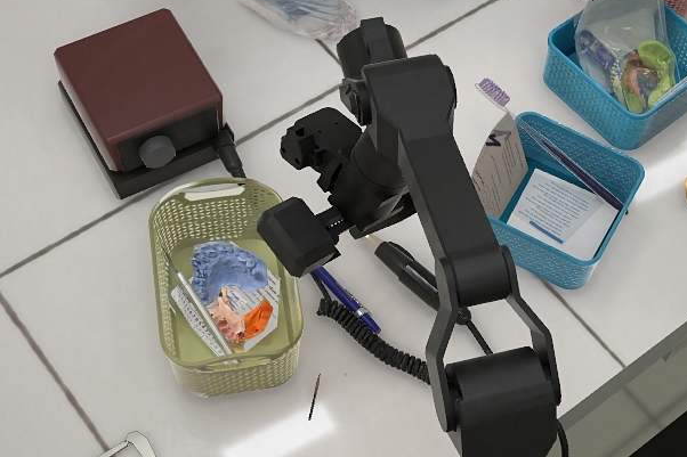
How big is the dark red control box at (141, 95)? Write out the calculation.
Actual span: about 16.6 cm
Edges: (113, 27), (176, 176)
Apparent span = sqrt((176 - 113)^2 + (176 - 27)^2) = 162 px
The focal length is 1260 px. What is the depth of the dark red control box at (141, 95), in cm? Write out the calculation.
Distance from the camera = focal length * actual span / apparent span = 1260 * 16.6 / 162 = 129.1 cm
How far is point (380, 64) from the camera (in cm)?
96.7
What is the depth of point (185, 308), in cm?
123.3
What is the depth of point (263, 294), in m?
1.253
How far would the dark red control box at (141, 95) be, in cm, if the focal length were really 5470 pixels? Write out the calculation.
Distance from the camera = focal length * actual span / apparent span = 5470 * 16.6 / 162 = 560.5 cm
